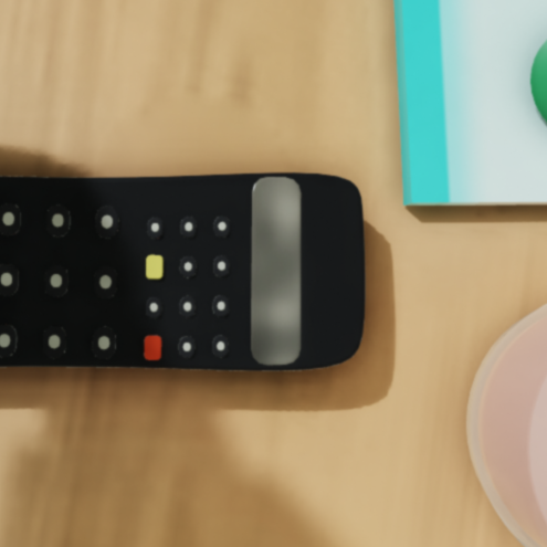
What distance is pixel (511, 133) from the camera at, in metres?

0.200 m.

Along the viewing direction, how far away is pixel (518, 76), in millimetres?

I'd estimate 201 mm.

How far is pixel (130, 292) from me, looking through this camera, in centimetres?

It's about 17.1 cm away.

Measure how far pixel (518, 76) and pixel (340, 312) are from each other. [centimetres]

Around 7.7 cm, point to point.

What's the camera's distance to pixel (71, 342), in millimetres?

Approximately 168 mm.

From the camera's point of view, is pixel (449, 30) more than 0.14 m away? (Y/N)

Y

